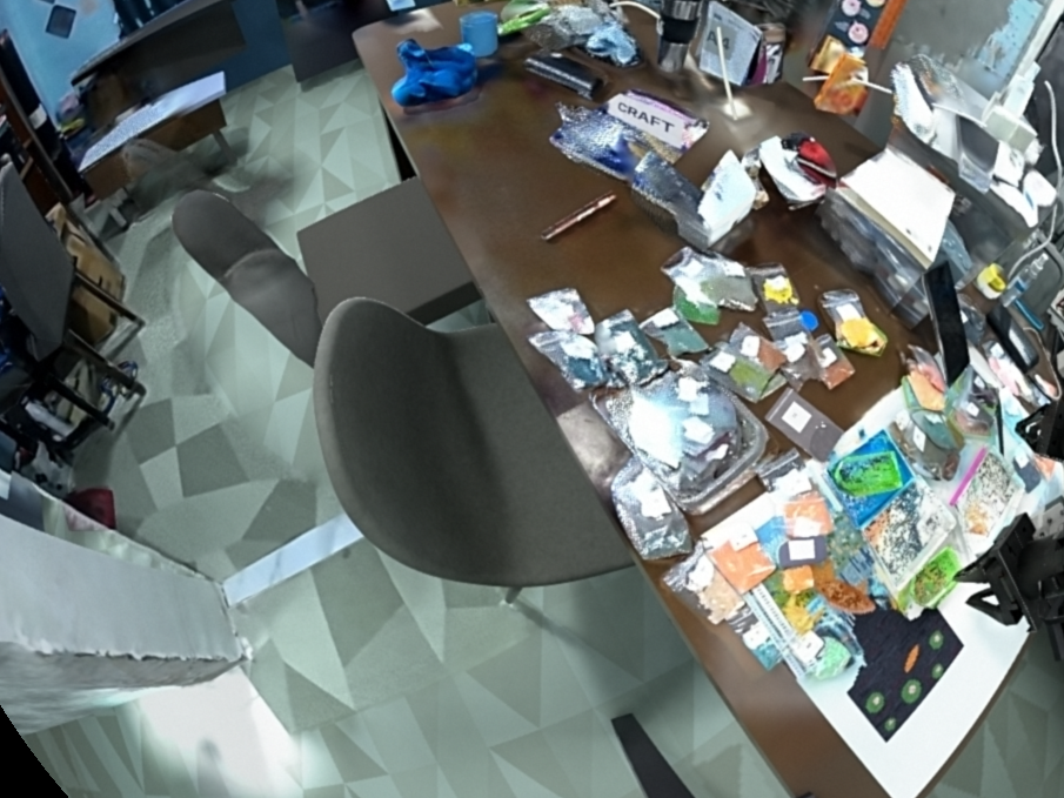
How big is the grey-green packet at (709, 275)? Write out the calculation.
Real size ≈ 12.5 cm
Edge pixels: (670, 257), (758, 299)
Apparent size = sqrt((758 - 670)^2 + (299 - 257)^2) = 98 px
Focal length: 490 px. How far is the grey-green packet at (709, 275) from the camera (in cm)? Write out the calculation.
Depth = focal length * real size / apparent size = 490 * 12.5 / 98 = 62.5 cm
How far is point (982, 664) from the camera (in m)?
0.34
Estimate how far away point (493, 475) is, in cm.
74.9
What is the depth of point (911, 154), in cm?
59.4
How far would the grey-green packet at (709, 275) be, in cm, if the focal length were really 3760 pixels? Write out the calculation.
Depth = focal length * real size / apparent size = 3760 * 12.5 / 98 = 479.6 cm
